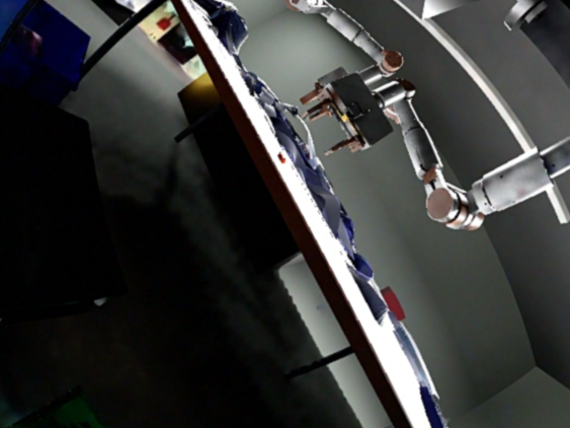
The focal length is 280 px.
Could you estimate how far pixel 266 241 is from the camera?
2.169 metres

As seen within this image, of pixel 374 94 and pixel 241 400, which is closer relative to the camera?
pixel 374 94

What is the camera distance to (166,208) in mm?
1467

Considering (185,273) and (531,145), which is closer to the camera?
(531,145)

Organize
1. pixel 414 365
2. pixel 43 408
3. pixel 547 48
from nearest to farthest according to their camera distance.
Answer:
1. pixel 547 48
2. pixel 43 408
3. pixel 414 365

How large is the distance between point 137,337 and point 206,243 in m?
0.893

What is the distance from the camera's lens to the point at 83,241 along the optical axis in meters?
0.427

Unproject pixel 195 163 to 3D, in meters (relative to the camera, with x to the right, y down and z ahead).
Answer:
(-0.735, -0.415, 2.199)

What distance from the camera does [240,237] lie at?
7.328 feet

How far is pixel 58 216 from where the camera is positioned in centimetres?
39.1

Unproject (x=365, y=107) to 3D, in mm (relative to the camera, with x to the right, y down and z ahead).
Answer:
(158, -211, 506)

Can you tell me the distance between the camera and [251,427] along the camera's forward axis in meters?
1.021

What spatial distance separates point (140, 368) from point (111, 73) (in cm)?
183.1

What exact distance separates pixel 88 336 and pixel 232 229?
1.580 meters

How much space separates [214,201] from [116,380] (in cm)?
163.4

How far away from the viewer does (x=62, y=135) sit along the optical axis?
473 millimetres

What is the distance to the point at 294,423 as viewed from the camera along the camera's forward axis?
1.323 meters

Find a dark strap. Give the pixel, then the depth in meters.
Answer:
(379, 309), 0.547 meters
